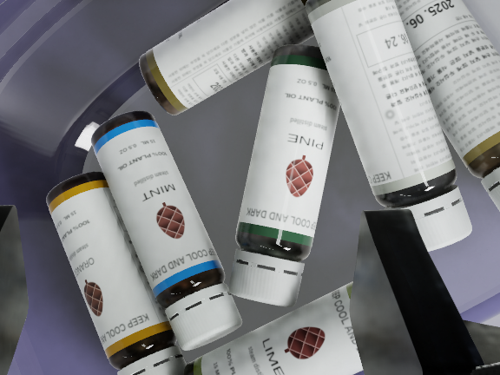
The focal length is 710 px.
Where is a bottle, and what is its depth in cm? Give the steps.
Pixel: (426, 169)
Edges: (342, 109), (423, 79)
Apparent size = √((423 − 342)² + (109 − 79)²) = 86 px
Real size ≈ 2.3 cm
Depth = focal length × real size / apparent size = 710 × 2.3 / 86 = 19.0 cm
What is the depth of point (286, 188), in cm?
20.8
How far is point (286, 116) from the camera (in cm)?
21.1
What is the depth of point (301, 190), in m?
0.209
